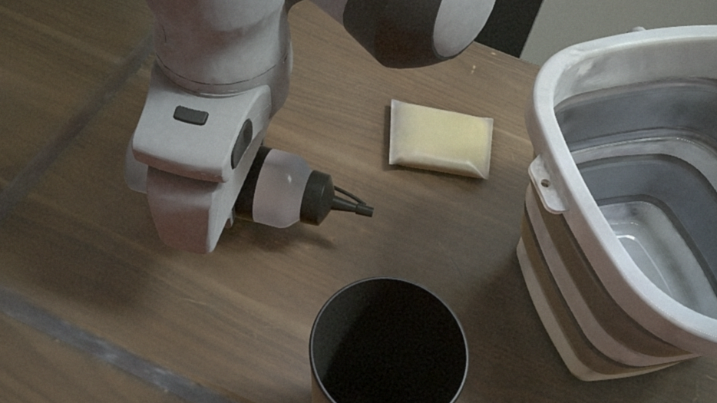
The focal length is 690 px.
[request] I'd like the distance from the camera to the black cup at column 371, row 351.
[reply] 19.4 inches
[request] In this image, which is closer: the spot at pixel column 338, row 305 or the spot at pixel column 490, row 28?
[reply] the spot at pixel column 338, row 305
[request] Which is further off, the spot at pixel column 158, row 346 or the spot at pixel column 652, row 199?
[reply] the spot at pixel column 652, row 199
[request] depth from camera for the spot at pixel column 499, row 47
[reply] 41.4 inches
[request] Estimate the camera's range to the spot at pixel column 344, row 231.
[reply] 24.5 inches
[request] how far away is the spot at pixel column 505, row 104 from the camera in this shot
[reply] 28.5 inches
